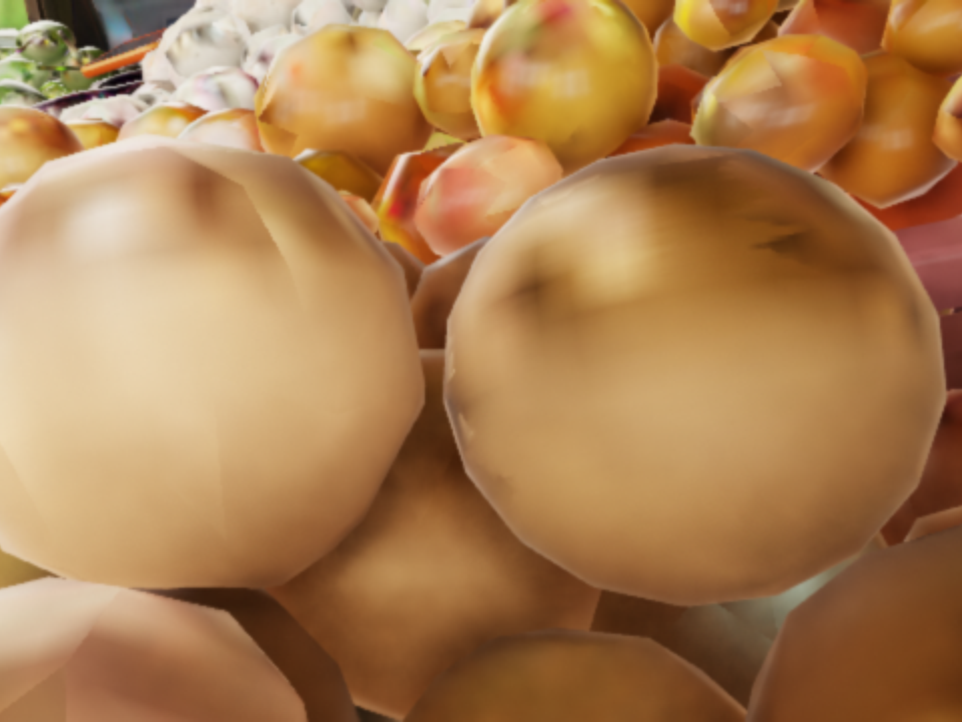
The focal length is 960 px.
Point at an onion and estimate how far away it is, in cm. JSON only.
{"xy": [790, 325], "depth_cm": 8.9}
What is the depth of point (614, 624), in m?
0.15
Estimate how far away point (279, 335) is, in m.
0.10
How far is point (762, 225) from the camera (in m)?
0.09
